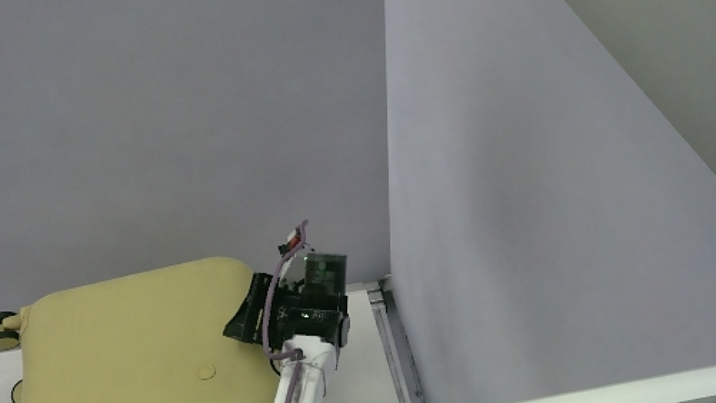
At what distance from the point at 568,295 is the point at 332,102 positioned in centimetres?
75.1

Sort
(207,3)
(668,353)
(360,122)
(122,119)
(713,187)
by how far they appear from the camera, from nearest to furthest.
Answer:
1. (713,187)
2. (668,353)
3. (207,3)
4. (122,119)
5. (360,122)

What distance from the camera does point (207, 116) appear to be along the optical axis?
4.575 feet

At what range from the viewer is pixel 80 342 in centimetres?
131.2

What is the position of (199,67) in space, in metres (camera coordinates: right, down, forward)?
(-0.250, -0.211, 1.331)

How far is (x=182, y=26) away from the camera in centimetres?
127.9

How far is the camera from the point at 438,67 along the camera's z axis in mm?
1067

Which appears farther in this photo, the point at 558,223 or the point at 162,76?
the point at 162,76

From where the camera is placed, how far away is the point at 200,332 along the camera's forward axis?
131.7 centimetres

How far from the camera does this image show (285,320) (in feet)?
3.550

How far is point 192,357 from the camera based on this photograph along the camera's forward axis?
1.280 m

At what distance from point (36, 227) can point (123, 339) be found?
0.307m

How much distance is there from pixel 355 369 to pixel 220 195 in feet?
1.301

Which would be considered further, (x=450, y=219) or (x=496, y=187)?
(x=450, y=219)

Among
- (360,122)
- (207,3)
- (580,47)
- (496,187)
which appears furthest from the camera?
(360,122)

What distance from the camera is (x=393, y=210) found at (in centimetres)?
156.7

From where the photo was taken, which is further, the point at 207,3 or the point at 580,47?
the point at 207,3

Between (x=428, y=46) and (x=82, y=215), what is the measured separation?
0.722 meters

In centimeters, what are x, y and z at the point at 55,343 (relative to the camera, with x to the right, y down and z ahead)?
(-46.9, 22.0, 131.3)

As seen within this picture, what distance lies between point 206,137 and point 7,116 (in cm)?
31.3

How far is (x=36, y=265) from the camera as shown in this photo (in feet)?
5.027

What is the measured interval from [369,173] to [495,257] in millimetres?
610

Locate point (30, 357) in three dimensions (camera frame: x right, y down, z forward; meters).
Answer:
(-0.503, 0.240, 1.303)
